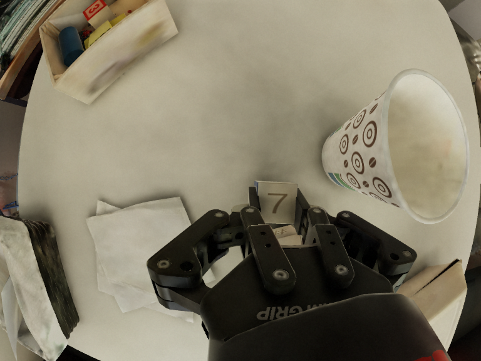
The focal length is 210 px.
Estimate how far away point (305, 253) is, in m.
0.093
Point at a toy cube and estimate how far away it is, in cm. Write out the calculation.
Location: (284, 206)
Edges: (274, 223), (276, 181)
Size in pixels = sqrt((276 - 274)^2 + (223 - 181)^2) = 42 px
Actual size ≈ 3.0 cm
Depth = focal length * actual size / size in pixels = 210 * 3.0 / 42 = 15.0 cm
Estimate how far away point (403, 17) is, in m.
0.190
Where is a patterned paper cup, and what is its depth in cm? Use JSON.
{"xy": [397, 141], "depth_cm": 15.0}
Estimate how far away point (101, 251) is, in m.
0.190
